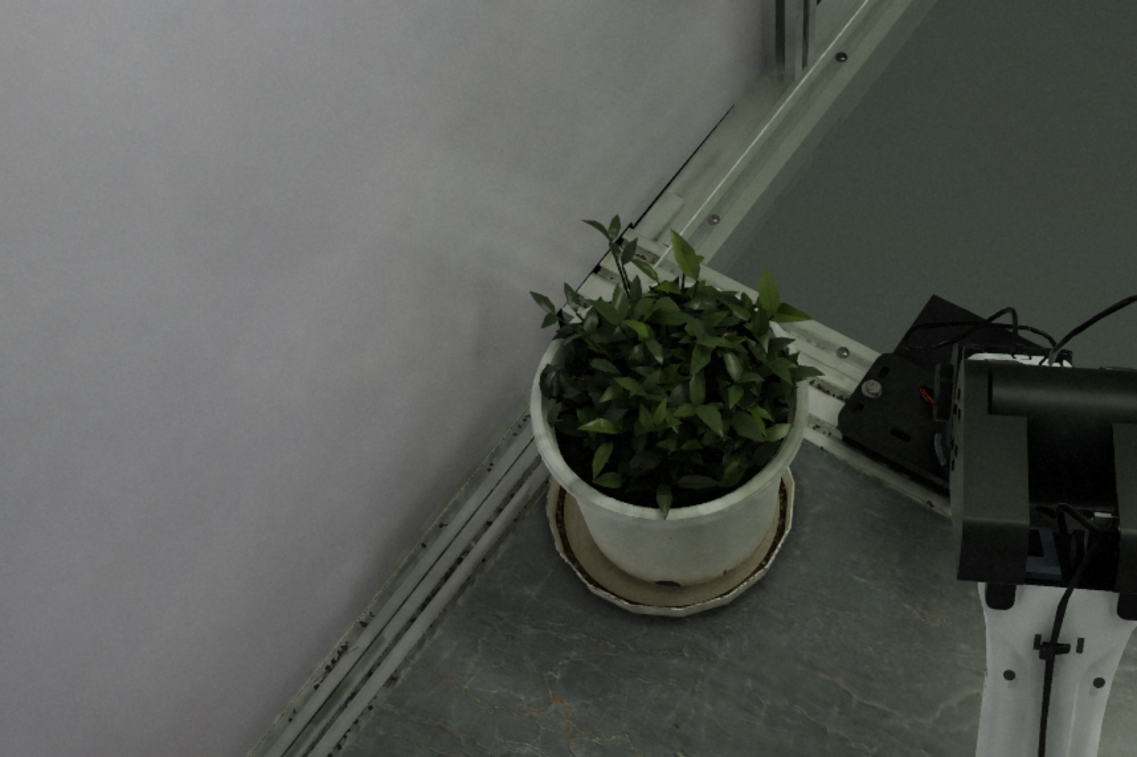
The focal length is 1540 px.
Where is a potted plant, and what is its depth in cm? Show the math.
Location: (659, 444)
Opposite edges: (532, 385), (795, 454)
Apparent size = √((795 - 532)² + (454 - 385)²) = 272 px
Actual size ≈ 16.7 cm
Depth = focal length × actual size / apparent size = 1540 × 16.7 / 272 = 94.6 cm
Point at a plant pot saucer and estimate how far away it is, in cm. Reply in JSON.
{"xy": [596, 563], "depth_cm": 103.6}
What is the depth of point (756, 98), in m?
1.23
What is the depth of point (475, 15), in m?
0.86
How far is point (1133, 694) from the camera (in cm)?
97.6
